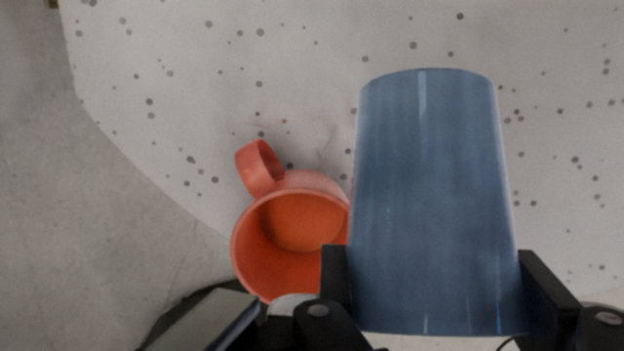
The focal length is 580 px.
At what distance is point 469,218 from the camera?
13.7 centimetres

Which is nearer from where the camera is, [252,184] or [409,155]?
[409,155]

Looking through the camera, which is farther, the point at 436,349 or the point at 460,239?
the point at 436,349

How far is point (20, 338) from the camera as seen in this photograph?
39.17 inches

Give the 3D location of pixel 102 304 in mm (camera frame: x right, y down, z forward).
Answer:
(-348, 215, 969)

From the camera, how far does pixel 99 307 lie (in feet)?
3.186

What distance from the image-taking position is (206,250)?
3.052 feet

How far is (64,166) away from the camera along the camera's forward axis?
879 millimetres

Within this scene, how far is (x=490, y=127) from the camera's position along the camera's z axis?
148mm

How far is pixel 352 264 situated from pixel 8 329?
3.343 feet

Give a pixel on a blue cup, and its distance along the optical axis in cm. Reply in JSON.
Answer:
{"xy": [446, 174], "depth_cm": 14.0}

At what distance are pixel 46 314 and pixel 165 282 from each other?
21.5cm

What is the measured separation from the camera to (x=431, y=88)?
0.146m

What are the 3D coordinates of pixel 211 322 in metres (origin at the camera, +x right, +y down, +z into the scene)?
(-0.018, 0.027, 0.106)

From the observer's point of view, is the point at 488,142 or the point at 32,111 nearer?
the point at 488,142

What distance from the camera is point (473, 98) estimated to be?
147 mm

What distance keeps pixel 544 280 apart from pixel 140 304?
0.915 m
